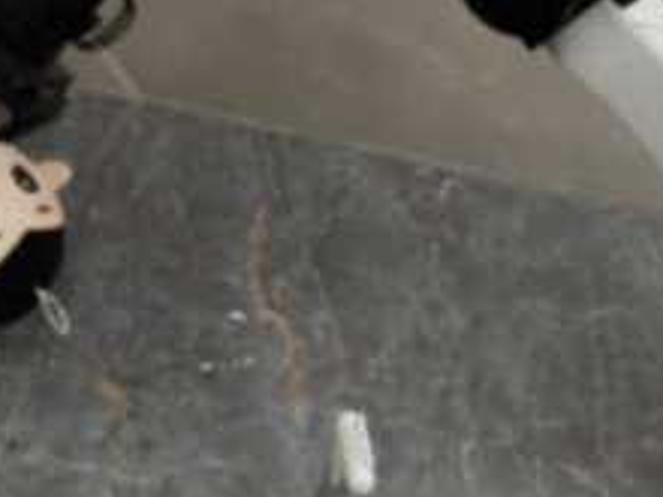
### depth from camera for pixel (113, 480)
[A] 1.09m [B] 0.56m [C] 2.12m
A

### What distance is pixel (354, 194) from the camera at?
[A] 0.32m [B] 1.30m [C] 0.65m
B

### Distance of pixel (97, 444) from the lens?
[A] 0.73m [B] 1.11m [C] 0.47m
B

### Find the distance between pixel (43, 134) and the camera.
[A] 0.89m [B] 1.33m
B

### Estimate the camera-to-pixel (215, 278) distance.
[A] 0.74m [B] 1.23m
B

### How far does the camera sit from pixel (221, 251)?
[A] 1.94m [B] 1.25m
B

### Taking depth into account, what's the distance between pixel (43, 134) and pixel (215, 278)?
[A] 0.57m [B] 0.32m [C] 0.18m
C

